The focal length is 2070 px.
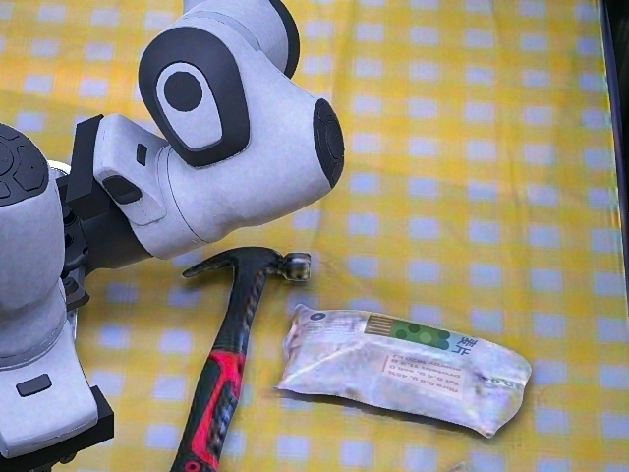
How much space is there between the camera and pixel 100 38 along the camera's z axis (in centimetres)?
208.9

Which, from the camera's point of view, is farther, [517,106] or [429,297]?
[517,106]

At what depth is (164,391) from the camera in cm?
179.0

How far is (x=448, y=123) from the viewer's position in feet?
6.694

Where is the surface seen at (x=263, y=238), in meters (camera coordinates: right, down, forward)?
(-0.047, 0.002, 1.919)

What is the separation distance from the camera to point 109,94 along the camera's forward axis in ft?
6.675

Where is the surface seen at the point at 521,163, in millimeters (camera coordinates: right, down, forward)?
(201, -70, 2009)

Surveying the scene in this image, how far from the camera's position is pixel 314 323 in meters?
1.827

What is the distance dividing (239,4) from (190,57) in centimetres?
10.3

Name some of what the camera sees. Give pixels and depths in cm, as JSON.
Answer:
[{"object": "white printed bag", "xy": [418, 378], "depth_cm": 178.2}]

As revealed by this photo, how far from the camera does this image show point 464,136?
203.0cm

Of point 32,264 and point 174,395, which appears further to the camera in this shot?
point 174,395

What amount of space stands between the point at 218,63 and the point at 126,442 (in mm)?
348

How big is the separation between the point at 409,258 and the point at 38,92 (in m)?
0.408

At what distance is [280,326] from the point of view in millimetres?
1848

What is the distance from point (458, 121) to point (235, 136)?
46.6 cm

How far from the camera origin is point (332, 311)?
1843 mm
